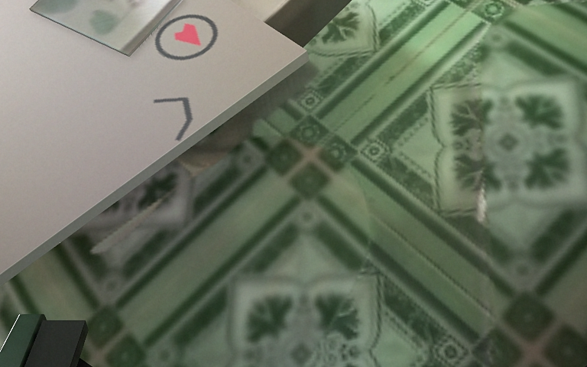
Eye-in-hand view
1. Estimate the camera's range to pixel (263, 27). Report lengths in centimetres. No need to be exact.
45
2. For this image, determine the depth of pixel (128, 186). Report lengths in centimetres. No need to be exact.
42
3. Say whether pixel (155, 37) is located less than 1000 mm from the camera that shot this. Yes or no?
yes
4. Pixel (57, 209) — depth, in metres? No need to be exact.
0.42
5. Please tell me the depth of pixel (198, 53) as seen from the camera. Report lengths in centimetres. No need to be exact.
45
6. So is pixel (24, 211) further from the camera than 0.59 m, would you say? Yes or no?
no
